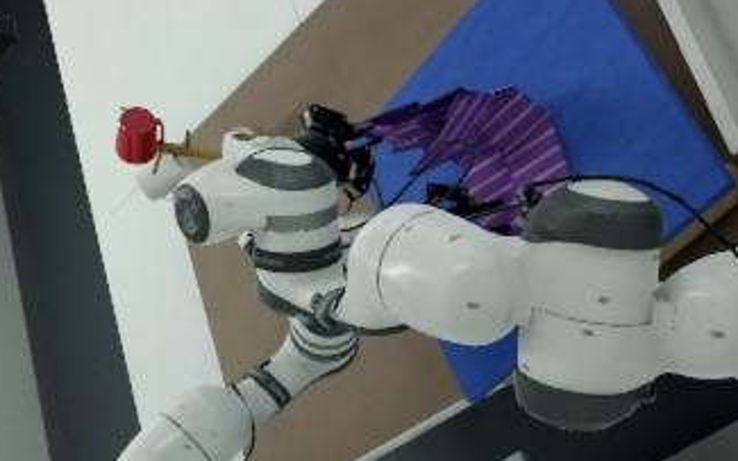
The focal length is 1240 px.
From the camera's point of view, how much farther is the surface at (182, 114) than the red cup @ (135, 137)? 0.42 m.
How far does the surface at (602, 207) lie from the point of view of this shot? 1.04 m.
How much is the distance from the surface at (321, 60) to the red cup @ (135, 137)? 0.37 m.
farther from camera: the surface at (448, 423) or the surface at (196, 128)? The surface at (448, 423).
